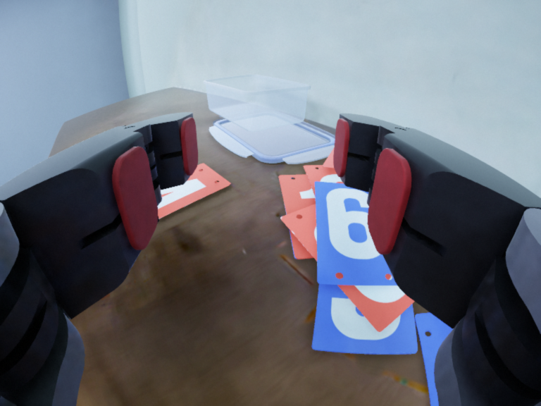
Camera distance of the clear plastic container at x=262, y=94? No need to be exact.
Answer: 15 in
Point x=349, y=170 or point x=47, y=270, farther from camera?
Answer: point x=349, y=170
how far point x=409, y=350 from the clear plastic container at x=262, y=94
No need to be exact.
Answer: 16 in
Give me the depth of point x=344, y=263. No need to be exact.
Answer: 7 in
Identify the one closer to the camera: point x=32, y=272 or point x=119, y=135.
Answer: point x=32, y=272
